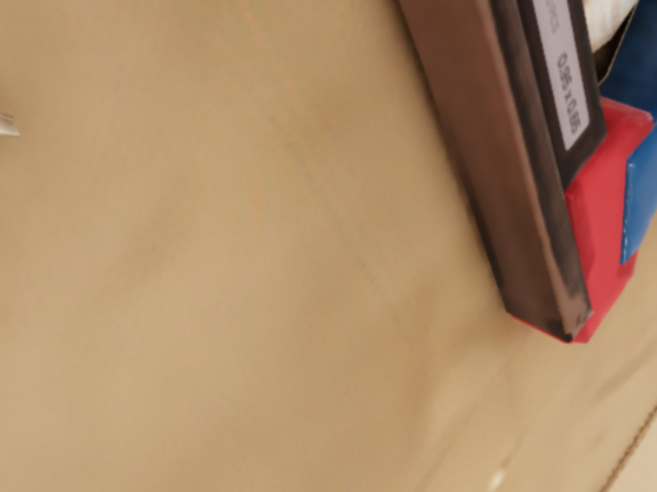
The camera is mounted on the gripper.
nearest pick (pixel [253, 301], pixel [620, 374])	Pixel [253, 301].
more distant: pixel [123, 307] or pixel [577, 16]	Pixel [577, 16].
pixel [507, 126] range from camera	8.1 inches.
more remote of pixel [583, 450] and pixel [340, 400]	Pixel [583, 450].
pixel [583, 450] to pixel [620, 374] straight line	1.0 inches.
